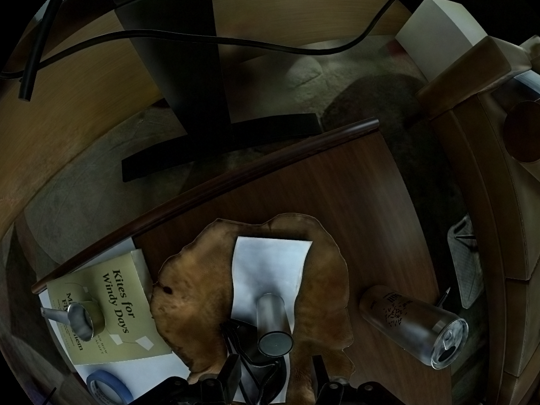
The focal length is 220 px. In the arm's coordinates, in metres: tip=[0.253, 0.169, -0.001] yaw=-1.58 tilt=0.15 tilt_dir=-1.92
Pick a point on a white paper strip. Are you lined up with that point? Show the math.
White paper strip: pixel (258, 266)
Where the gripper would land: (271, 340)
Offset right in the picture ≈ -0.010 m
Offset up in the picture ≈ 0.060 m
Picture right, in the arm's axes = (cos(yaw), sin(yaw)) = (cos(-1.58), sin(-1.58)) = (-0.009, -1.000)
Picture up, in the arm's axes = (-sin(yaw), cos(yaw)) = (1.000, -0.009)
Move = offset right × picture right + offset up × picture up = -0.010 × (-0.009, -1.000) + 0.060 × (1.000, -0.009) = (0.060, 0.009) m
Goal = tip + move = (0.253, 0.169) + (0.060, 0.009) = (0.313, 0.178) m
Length of the move = √(0.060² + 0.009²) = 0.061 m
Lined up (within 0.02 m)? 0.061 ≥ 0.02, so no
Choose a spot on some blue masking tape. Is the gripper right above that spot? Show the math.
Blue masking tape: pixel (114, 384)
Where the gripper would land: (271, 340)
Offset right in the picture ≈ -0.260 m
Offset up in the picture ≈ -0.166 m
Picture right, in the arm's axes = (cos(yaw), sin(yaw)) = (cos(-1.58), sin(-1.58)) = (-0.009, -1.000)
Picture up, in the arm's axes = (-sin(yaw), cos(yaw)) = (1.000, -0.009)
Move = offset right × picture right + offset up × picture up = -0.260 × (-0.009, -1.000) + (-0.166) × (1.000, -0.009) = (-0.164, 0.261) m
Goal = tip + move = (0.253, 0.169) + (-0.164, 0.261) = (0.089, 0.430) m
Length of the move = √((-0.164)² + 0.261²) = 0.308 m
Lined up (within 0.02 m)? 0.308 ≥ 0.02, so no
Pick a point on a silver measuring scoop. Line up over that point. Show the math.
Silver measuring scoop: pixel (86, 324)
Where the gripper would land: (271, 340)
Offset right in the picture ≈ -0.259 m
Offset up in the picture ≈ -0.041 m, ignoring height (the point only appears above the landing spot because of the viewpoint)
Picture right, in the arm's axes = (cos(yaw), sin(yaw)) = (cos(-1.58), sin(-1.58)) = (-0.009, -1.000)
Picture up, in the arm's axes = (-sin(yaw), cos(yaw)) = (1.000, -0.009)
Move = offset right × picture right + offset up × picture up = -0.259 × (-0.009, -1.000) + (-0.041) × (1.000, -0.009) = (-0.039, 0.259) m
Goal = tip + move = (0.253, 0.169) + (-0.039, 0.259) = (0.214, 0.428) m
Length of the move = √((-0.039)² + 0.259²) = 0.262 m
Lined up already (within 0.02 m)? 0.262 ≥ 0.02, so no
